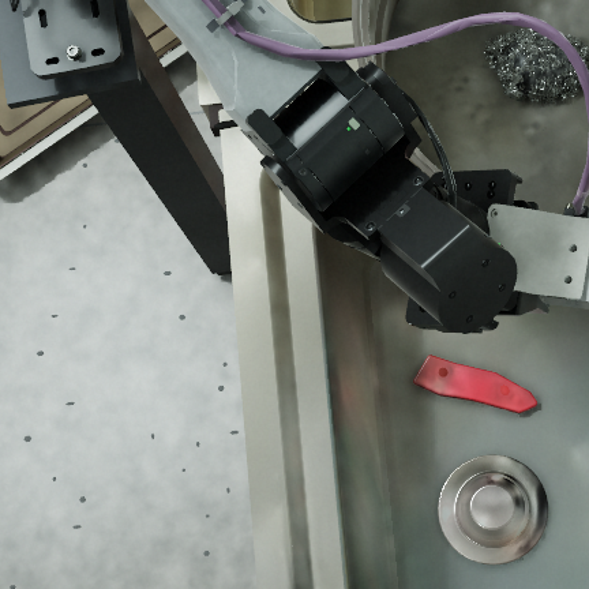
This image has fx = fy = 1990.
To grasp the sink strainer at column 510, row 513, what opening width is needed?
roughly 0.3 ft
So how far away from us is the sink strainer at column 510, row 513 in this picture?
roughly 5.1 ft
